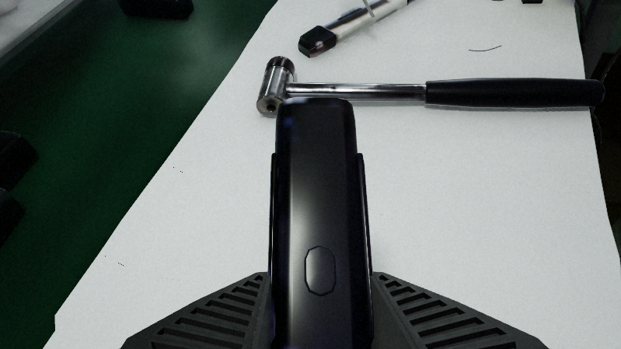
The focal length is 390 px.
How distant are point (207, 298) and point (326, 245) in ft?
0.121

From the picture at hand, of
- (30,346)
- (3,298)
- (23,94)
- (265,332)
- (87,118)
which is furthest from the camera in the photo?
(23,94)

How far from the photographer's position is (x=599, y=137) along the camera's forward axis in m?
0.536

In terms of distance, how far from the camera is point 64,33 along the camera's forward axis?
20.05 inches

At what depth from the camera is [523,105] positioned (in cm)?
32.6

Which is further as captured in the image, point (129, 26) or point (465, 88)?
point (129, 26)

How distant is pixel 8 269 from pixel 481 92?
398 millimetres

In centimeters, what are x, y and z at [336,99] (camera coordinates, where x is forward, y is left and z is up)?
(13.4, -0.8, 2.5)

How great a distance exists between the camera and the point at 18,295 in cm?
27.9

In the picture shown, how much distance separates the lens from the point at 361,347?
0.104 metres

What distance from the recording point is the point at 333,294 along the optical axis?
0.108 metres

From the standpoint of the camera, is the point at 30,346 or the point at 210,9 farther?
the point at 210,9

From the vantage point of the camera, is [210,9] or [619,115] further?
[619,115]

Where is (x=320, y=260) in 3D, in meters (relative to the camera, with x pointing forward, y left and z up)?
(0.111, -0.003, -0.024)

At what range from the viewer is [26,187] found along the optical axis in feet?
1.127

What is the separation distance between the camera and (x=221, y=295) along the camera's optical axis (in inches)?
3.76

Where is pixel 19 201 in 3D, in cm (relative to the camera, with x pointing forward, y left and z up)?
(33.4, 25.6, -2.4)

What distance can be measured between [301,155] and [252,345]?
6.4 cm

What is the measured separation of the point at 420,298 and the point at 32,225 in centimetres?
33.9

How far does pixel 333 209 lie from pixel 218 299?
0.043 metres

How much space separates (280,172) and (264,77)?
0.824 feet

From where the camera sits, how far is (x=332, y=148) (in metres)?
0.126

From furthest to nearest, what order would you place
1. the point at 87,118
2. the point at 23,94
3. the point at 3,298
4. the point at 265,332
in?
the point at 23,94 > the point at 87,118 > the point at 3,298 > the point at 265,332
